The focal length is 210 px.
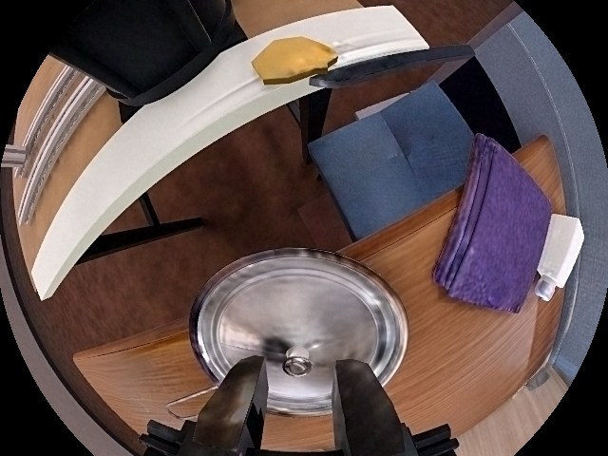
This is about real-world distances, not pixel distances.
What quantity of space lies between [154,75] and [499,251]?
21.3cm

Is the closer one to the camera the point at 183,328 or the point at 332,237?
the point at 183,328

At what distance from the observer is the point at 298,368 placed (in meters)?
0.078

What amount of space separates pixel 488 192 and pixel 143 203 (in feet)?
2.289

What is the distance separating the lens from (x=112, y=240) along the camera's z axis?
1.060ft

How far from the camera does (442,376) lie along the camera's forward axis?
118 millimetres

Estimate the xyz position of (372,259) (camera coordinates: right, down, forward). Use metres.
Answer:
(0.036, 0.017, 0.106)

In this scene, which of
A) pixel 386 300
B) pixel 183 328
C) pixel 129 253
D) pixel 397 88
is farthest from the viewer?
pixel 129 253

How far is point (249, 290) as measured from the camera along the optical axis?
89 mm

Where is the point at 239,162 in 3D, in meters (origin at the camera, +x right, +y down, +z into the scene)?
(-0.244, -0.247, 0.761)

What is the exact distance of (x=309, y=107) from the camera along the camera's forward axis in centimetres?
27.2

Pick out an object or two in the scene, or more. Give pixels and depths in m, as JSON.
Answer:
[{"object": "silver pan", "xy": [360, 267], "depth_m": 0.080}, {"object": "purple folded cloth", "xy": [486, 225], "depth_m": 0.092}]

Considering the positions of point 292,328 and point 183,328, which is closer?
point 292,328

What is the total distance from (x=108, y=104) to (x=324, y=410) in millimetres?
268

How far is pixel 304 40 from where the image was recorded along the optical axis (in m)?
0.073

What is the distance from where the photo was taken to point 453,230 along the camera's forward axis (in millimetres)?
100

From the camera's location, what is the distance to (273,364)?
3.56 inches

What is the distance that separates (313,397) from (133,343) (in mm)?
148
